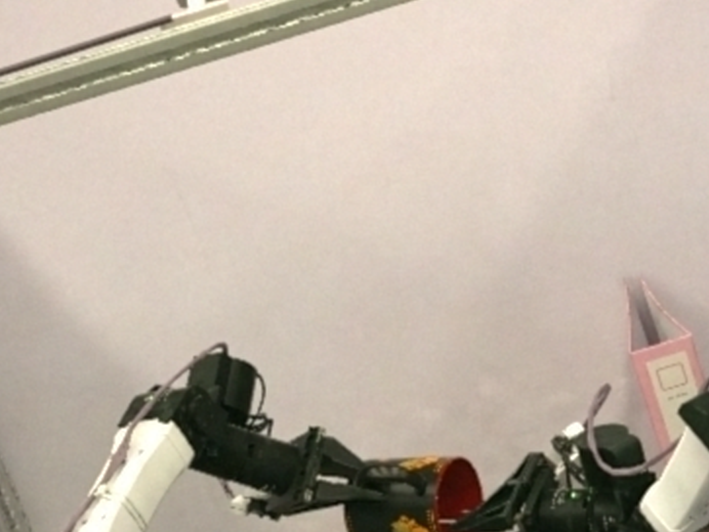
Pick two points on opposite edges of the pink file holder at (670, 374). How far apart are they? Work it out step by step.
Real size ~ 7.4 cm
Opposite edges: (633, 366), (695, 346)
Apparent size = sqrt((695 - 633)**2 + (366 - 346)**2) = 65 px
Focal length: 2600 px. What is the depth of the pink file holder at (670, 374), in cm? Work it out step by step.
Distance = focal length * real size / apparent size = 2600 * 7.4 / 65 = 296.0 cm
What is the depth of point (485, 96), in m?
3.152
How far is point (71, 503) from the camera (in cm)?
328.9
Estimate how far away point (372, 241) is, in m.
3.203
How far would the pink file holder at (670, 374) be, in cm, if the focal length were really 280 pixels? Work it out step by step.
Distance = focal length * real size / apparent size = 280 * 7.4 / 65 = 31.9 cm
